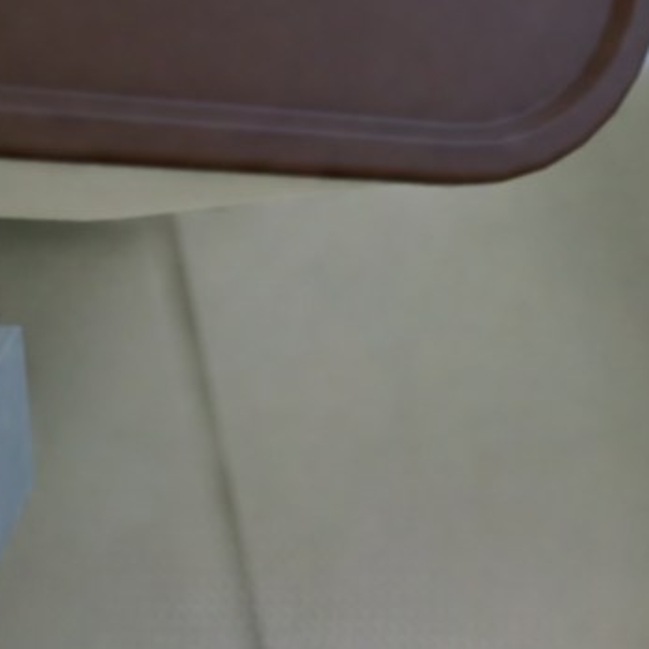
Prompt: Pixel <278, 402> closer than pixel <326, 134>?
Response: no

Prompt: Can you tell how far pixel <73, 484> is from the camera?
Response: around 349 mm

Prompt: Nearer to camera: pixel <80, 434>, or pixel <594, 424>?
Response: pixel <80, 434>

Prompt: Estimate depth: pixel <490, 627>.
Response: around 400 mm

Prompt: depth of pixel <196, 530>
Response: around 362 mm

Prompt: In three-dimensional space, how far apart are pixel <594, 424> and pixel <80, 434>?
Response: around 145 mm

Prompt: How far is it from pixel <73, 484> over to pixel <278, 402>?
Response: around 54 mm

